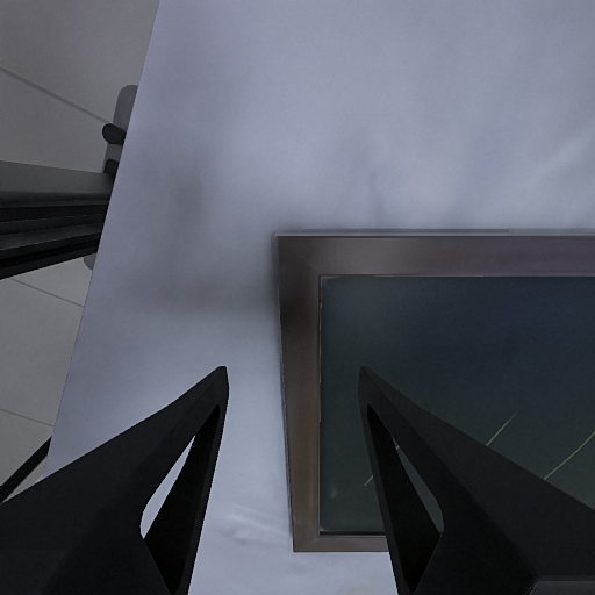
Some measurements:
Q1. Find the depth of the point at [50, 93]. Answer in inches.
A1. 29.7 inches

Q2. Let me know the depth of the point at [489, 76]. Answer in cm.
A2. 14.0 centimetres

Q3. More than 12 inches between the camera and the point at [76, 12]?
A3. yes

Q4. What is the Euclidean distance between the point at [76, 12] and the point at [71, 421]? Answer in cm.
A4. 102.7 centimetres

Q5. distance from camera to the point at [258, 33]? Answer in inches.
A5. 5.3 inches

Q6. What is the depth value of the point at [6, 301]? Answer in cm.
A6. 95.8 centimetres

